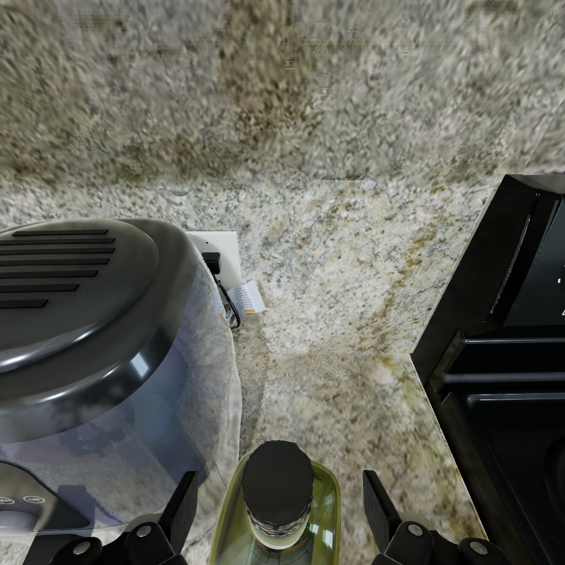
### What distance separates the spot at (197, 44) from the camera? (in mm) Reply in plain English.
231 millimetres, roughly.

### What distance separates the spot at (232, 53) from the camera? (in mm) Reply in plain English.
235 millimetres, roughly.

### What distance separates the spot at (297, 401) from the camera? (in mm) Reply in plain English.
451 millimetres, roughly.

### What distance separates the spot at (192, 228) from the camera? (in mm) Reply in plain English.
343 millimetres, roughly.

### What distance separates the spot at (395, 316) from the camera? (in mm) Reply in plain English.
455 millimetres, roughly.

